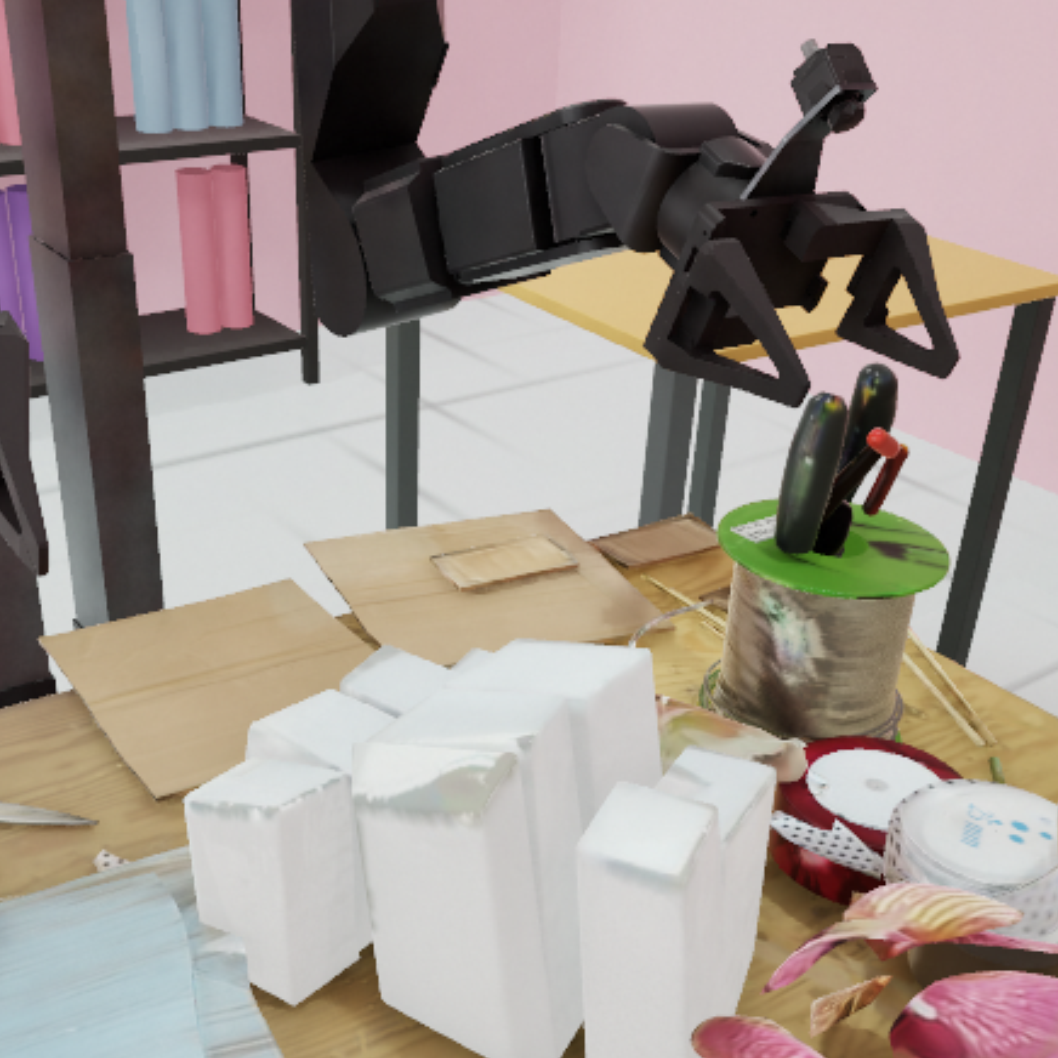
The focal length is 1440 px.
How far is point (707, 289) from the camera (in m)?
0.65
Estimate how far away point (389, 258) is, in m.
0.93
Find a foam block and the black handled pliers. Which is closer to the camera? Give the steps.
Foam block: at (488, 850), depth ≈ 46.1 cm
Black handled pliers: at (840, 433), depth ≈ 59.8 cm
Comparison: 46.1 < 59.8
Closer: foam block
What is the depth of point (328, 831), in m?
0.52
